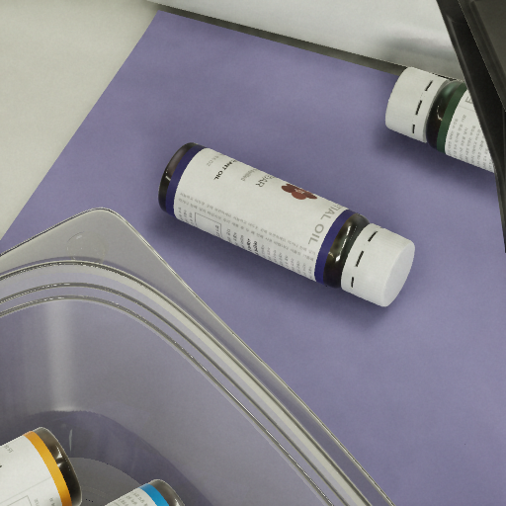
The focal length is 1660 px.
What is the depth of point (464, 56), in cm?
32.8
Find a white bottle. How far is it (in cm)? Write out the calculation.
Pixel: (259, 229)
Edge pixels: (164, 170), (348, 252)
Apparent size = sqrt((348 - 164)^2 + (252 - 170)^2) = 201 px
Real size ≈ 6.3 cm
Distance = focal length * real size / apparent size = 1660 * 6.3 / 201 = 52.0 cm
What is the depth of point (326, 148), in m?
0.540
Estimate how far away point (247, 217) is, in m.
0.494
